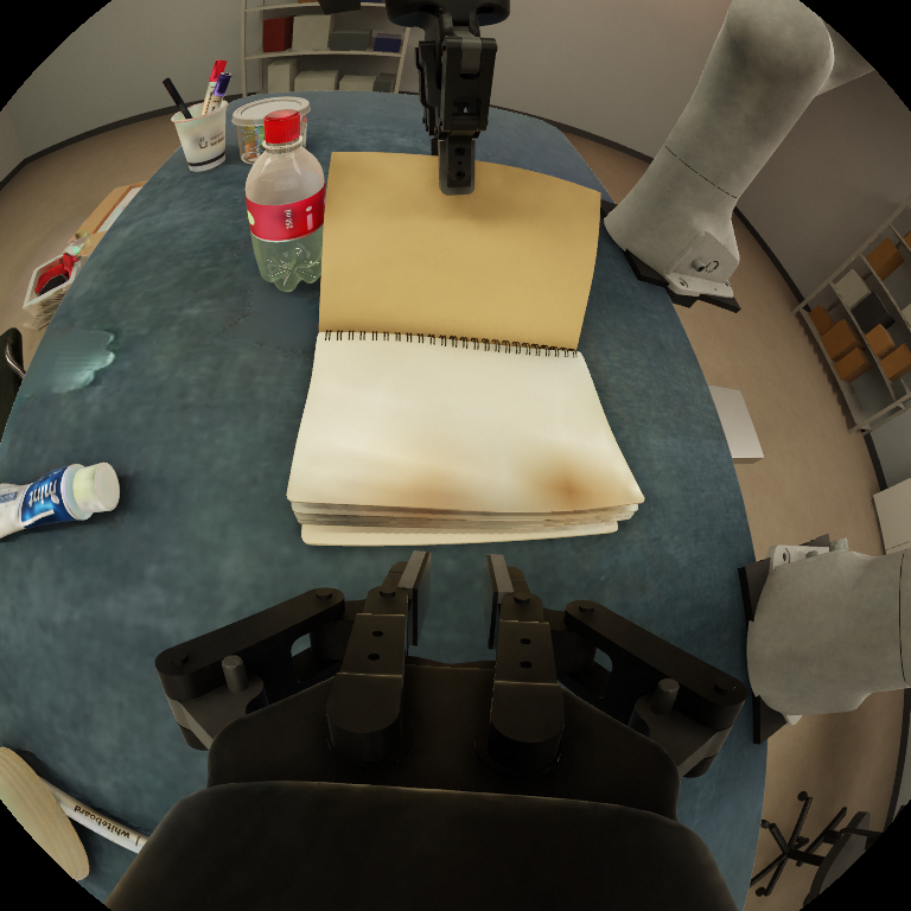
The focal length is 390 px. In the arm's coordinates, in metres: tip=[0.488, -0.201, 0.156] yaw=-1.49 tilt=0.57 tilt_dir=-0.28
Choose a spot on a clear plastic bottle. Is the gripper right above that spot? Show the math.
Clear plastic bottle: pixel (287, 255)
Going straight down, the gripper lands at: (427, 592)
Gap right in the picture ≈ -0.126 m
Gap up in the picture ≈ 0.206 m
Picture right, in the arm's axes = (cos(yaw), sin(yaw)) = (cos(-1.49), sin(-1.49)) = (0.081, -0.997)
Picture up, in the arm's axes = (-sin(yaw), cos(yaw)) = (0.997, 0.081)
Move = gap right × picture right + gap up × picture up = -0.126 × (0.081, -0.997) + 0.206 × (0.997, 0.081) = (0.195, 0.142) m
Target = tip + move = (0.488, -0.201) + (0.195, 0.142) = (0.683, -0.059) m
Length of the move = √(0.195² + 0.142²) = 0.241 m
Lined up (within 0.02 m)? 0.241 ≥ 0.02, so no
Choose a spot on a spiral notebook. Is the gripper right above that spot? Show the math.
Spiral notebook: pixel (460, 368)
Going straight down, the gripper lands at: (427, 592)
Gap right in the picture ≈ 0.010 m
Gap up in the picture ≈ 0.148 m
Picture right, in the arm's axes = (cos(yaw), sin(yaw)) = (cos(-1.49), sin(-1.49)) = (0.081, -0.997)
Picture up, in the arm's axes = (-sin(yaw), cos(yaw)) = (0.997, 0.081)
Move = gap right × picture right + gap up × picture up = 0.010 × (0.081, -0.997) + 0.148 × (0.997, 0.081) = (0.148, 0.002) m
Target = tip + move = (0.488, -0.201) + (0.148, 0.002) = (0.636, -0.199) m
Length of the move = √(0.148² + 0.002²) = 0.148 m
Lined up (within 0.02 m)? 0.148 ≥ 0.02, so no
